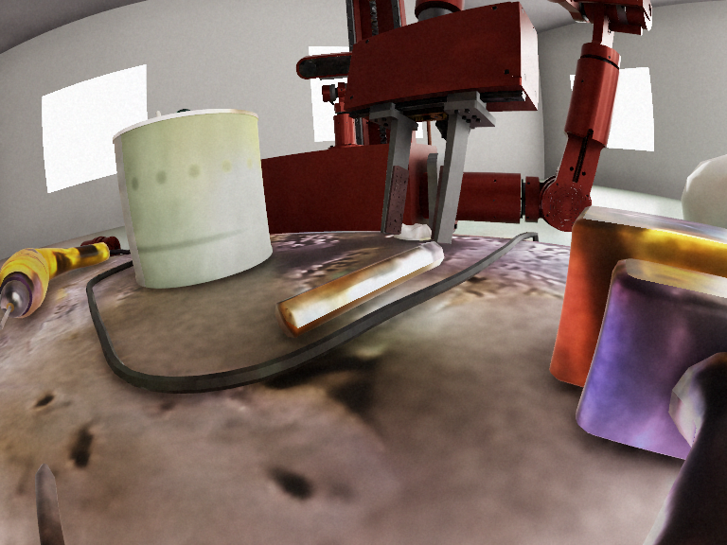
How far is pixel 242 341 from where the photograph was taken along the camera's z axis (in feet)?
0.570

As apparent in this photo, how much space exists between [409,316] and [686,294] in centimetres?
14.9

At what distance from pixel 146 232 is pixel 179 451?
224mm

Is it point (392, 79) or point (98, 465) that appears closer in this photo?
point (98, 465)

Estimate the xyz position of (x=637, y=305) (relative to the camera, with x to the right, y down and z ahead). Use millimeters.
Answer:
(71, 8, 64)

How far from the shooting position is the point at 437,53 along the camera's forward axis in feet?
0.665

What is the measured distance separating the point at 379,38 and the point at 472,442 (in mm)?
303

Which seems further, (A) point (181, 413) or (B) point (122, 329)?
(B) point (122, 329)

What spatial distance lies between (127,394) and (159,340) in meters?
0.056

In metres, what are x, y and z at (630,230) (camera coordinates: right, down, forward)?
(0.088, -0.014, 0.083)

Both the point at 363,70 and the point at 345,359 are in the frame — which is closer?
the point at 345,359

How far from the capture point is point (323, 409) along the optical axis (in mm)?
120

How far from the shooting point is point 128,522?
61mm

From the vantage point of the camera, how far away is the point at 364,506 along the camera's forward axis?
77 millimetres

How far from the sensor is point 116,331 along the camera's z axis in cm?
18.6

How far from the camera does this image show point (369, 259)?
1.009 feet

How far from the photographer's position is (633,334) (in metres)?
0.066
